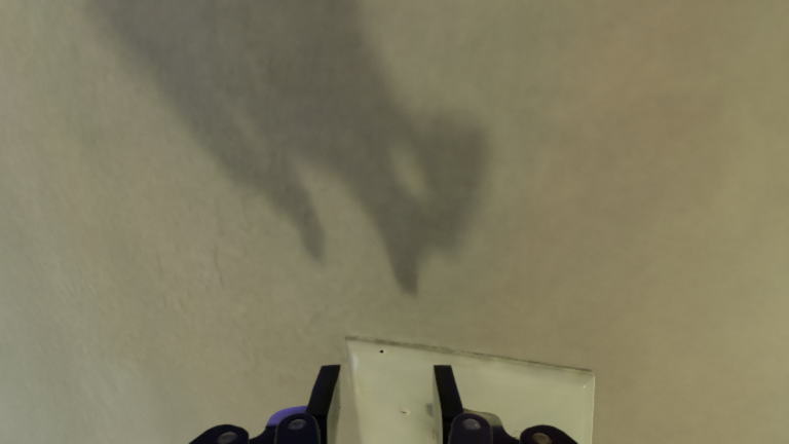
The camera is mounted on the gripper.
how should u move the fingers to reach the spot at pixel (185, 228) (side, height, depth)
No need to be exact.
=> Head 5 inches to the left, 2 inches up and 4 inches forward.
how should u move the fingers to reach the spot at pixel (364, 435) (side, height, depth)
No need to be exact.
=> Head 1 inch to the left, 3 inches down and 3 inches forward.
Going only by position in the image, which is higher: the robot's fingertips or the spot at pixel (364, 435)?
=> The robot's fingertips are higher in the image.
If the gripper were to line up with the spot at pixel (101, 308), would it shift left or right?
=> Left.
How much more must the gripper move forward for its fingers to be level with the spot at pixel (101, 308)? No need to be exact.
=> It's 6 inches.
